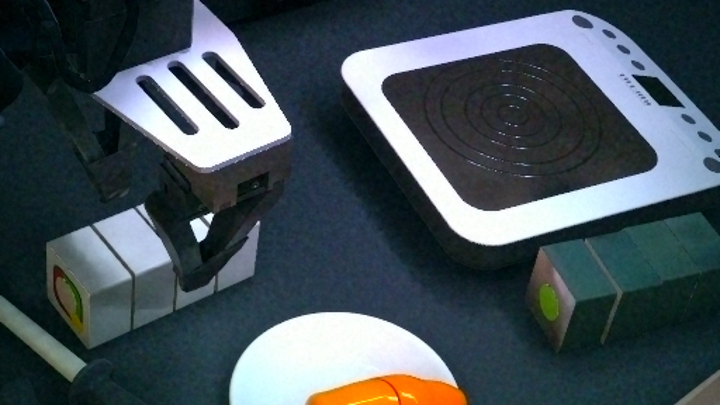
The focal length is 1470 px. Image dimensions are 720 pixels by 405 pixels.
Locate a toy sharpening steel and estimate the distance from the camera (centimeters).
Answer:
(96, 376), 60.9 centimeters

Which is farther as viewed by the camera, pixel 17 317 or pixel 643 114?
pixel 643 114

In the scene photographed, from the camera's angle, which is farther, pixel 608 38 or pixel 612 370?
pixel 608 38

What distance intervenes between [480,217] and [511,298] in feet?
0.144

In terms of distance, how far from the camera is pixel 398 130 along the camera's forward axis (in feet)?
2.386

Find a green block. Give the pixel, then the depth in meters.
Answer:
(651, 236), 0.690 meters

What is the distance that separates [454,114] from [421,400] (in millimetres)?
189

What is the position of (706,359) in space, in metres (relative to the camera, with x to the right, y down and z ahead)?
(0.163, 0.074, 0.689)

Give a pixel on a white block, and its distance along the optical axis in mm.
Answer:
[146, 267], 633 mm

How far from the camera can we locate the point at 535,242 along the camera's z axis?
693 mm

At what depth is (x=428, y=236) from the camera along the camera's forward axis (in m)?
0.724

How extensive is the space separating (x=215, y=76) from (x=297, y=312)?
0.155m

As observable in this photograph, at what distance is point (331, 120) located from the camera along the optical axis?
77.9 centimetres

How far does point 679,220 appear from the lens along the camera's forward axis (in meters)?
0.702

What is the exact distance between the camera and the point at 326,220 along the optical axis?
72.3 cm

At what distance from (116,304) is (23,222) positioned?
8.8 cm

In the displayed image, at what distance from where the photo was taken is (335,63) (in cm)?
81.5

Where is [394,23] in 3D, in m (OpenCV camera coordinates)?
(0.020, -0.104, 0.850)

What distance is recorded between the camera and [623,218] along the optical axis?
0.715m

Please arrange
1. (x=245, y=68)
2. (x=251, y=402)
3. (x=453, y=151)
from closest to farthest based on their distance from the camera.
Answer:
1. (x=245, y=68)
2. (x=251, y=402)
3. (x=453, y=151)
